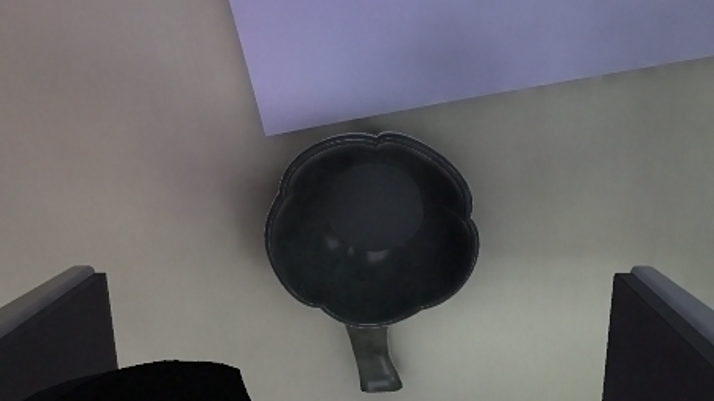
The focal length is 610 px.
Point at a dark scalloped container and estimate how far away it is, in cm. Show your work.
Location: (414, 251)
Edge pixels: (276, 195), (447, 299)
Apparent size = sqrt((447 - 276)^2 + (299 - 195)^2) = 200 px
True size: about 6.4 cm
Distance = focal length * true size / apparent size = 610 * 6.4 / 200 = 19.5 cm
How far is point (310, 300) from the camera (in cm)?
19.6
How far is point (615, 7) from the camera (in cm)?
17.6
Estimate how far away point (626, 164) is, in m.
0.201
